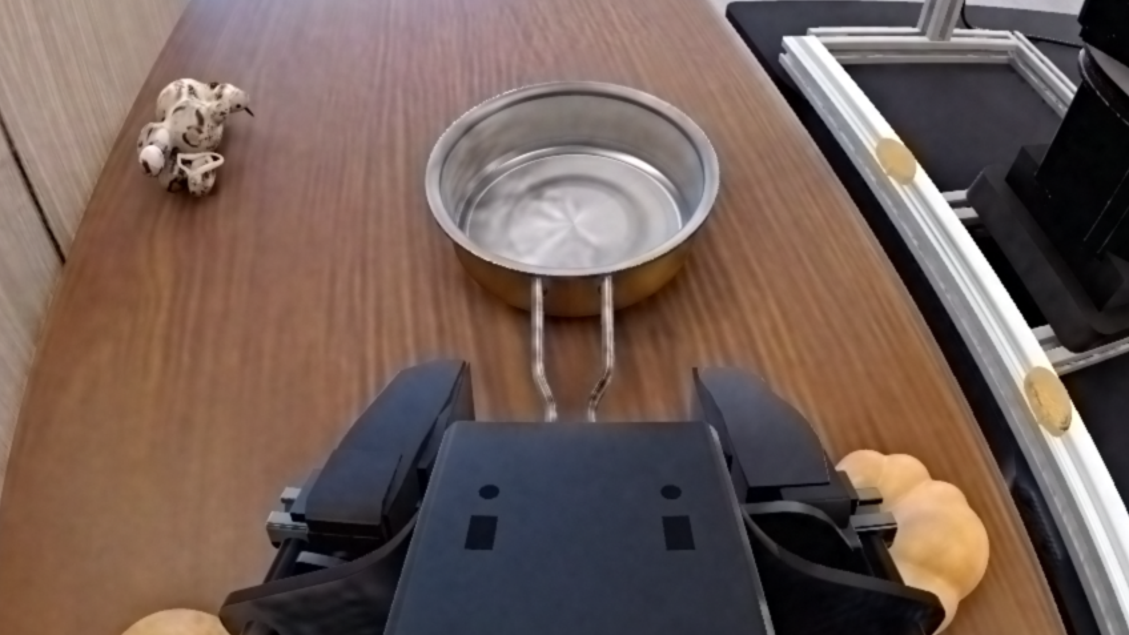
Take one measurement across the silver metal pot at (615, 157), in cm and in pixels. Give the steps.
Real size ≈ 9.0 cm
Opposite edges: (427, 162), (657, 290)
Size in the image = √((657 − 427)² + (290 − 162)²) = 263 px
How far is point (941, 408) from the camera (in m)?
0.20
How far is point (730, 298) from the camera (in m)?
0.23
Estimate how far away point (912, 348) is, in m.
0.21
